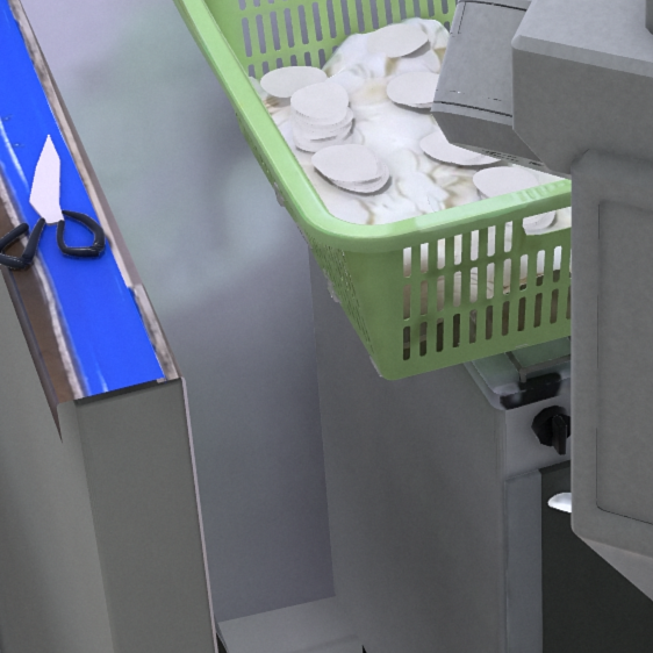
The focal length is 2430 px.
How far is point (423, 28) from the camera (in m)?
2.394
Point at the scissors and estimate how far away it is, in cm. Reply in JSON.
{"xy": [43, 178], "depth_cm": 173.7}
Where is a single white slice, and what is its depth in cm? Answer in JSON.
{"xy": [395, 38], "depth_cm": 236.8}
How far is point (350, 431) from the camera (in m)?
2.620
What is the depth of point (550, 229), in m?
2.139
